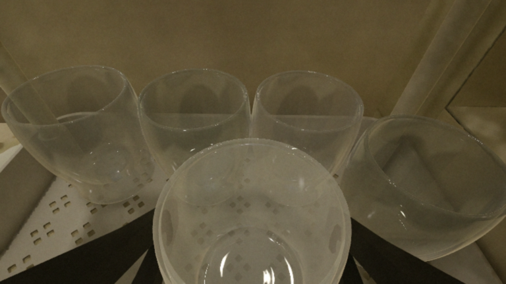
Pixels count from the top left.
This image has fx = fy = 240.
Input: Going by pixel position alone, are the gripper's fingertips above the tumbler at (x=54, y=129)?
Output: no
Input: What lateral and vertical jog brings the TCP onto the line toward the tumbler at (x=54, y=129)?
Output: left by 10.4cm and up by 3.2cm
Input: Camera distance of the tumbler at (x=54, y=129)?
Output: around 12.6cm
